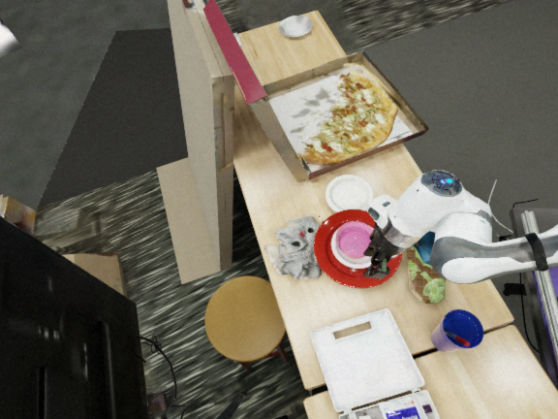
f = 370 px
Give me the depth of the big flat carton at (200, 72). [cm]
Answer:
122.8
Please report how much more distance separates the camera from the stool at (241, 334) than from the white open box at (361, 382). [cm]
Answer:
41.2
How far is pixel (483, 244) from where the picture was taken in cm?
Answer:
66.8
